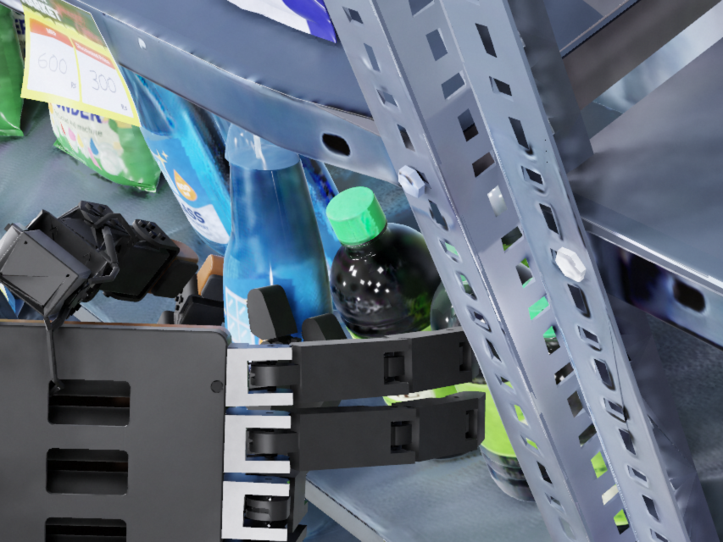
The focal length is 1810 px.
(1) How far is it from the price tag @ (79, 69) over to pixel (237, 426), in mm? Return JSON.
Solution: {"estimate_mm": 278}
(2) Estimate depth: the price tag @ (79, 69). In mm, please. Return JSON.
Solution: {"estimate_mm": 974}
(3) Depth of pixel (34, 385) from the viewer, in mm? Return JSON.
Solution: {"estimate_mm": 781}
(4) Is pixel (682, 454) more remote from the camera than pixel (364, 275)? Return JSON.
Solution: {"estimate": false}
(5) Pixel (237, 426) — depth, in mm? Return JSON.
Solution: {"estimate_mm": 781}
(6) Please report the distance between the lens and pixel (357, 465). In mm, please. Return JSON.
Solution: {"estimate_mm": 801}
